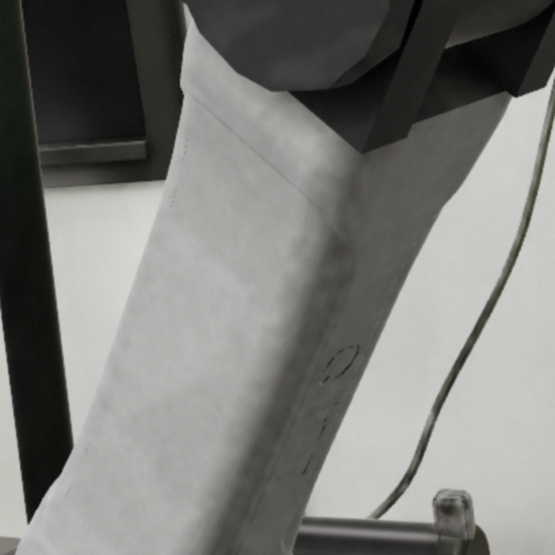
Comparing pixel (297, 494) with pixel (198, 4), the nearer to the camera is pixel (198, 4).
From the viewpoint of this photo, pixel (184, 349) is 0.469 m away.
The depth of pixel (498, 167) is 1.832 m.
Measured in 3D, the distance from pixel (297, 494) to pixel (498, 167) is 1.356 m.
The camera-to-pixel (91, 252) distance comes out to 1.990 m.
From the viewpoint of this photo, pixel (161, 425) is 0.484 m away.
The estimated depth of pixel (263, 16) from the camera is 0.387 m.
